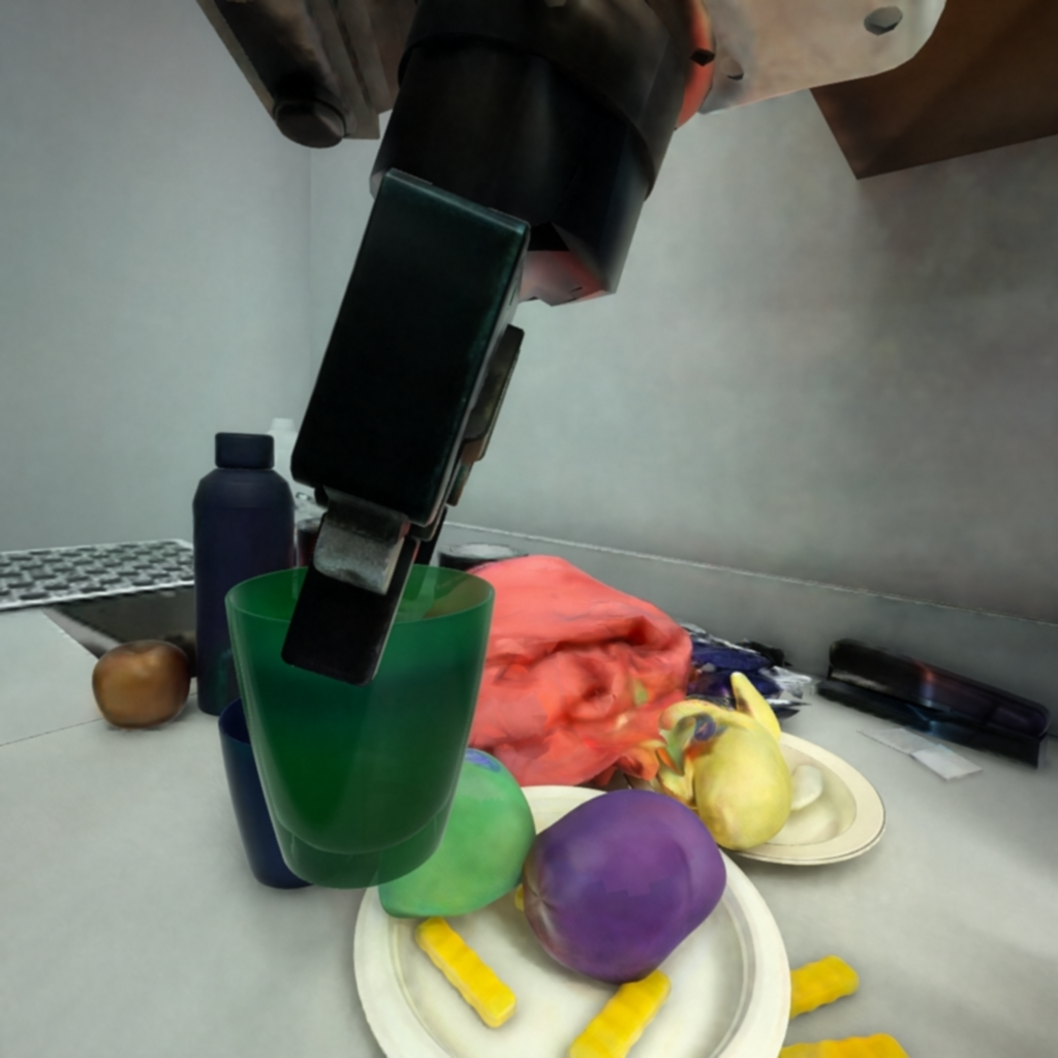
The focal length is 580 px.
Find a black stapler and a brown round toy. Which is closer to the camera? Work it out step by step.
Black stapler: pixel (868, 688), depth ≈ 54.4 cm
Brown round toy: pixel (147, 691), depth ≈ 41.6 cm
Comparison: 41.6 < 54.4
Answer: brown round toy
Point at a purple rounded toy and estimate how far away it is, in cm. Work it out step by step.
Pixel: (593, 862)
Opposite edges: (546, 952), (689, 809)
Size in pixels = √((689 - 546)² + (952 - 809)²) = 202 px
Real size ≈ 8.1 cm
Depth = focal length × real size / size in pixels = 580 × 8.1 / 202 = 23.3 cm
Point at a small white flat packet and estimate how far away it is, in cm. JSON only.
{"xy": [945, 761], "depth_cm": 43.3}
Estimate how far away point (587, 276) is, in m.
0.157
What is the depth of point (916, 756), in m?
0.439
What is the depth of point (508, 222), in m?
0.102
